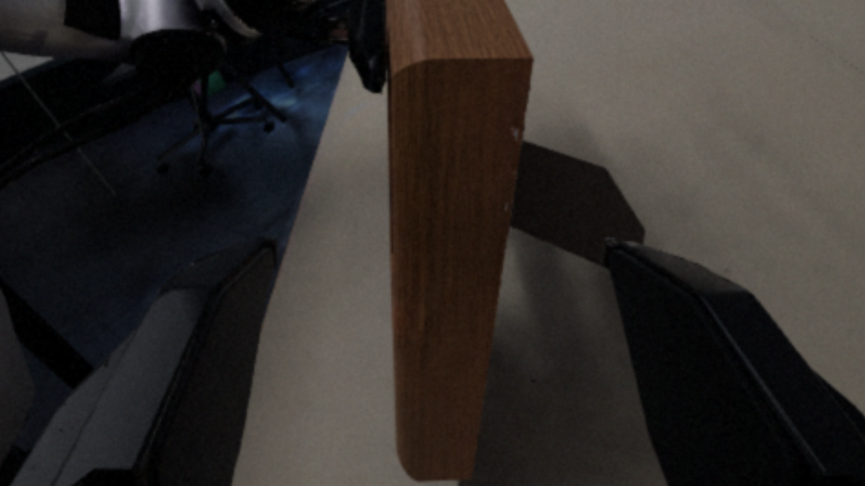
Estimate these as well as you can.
For a straight-on approach to the spot at pixel (465, 75), what lateral and vertical repositioning does the gripper need first?
Right 6 millimeters, up 25 millimeters.
How far from the tips of my gripper is the spot at pixel (840, 63)?
398 millimeters.
Determine whether the spot at pixel (726, 112) is within 800 millimeters of the end-effector fingertips.
Yes.
Along the gripper's axis, how far is the spot at pixel (465, 75) ahead of the jaws?
25 millimeters.
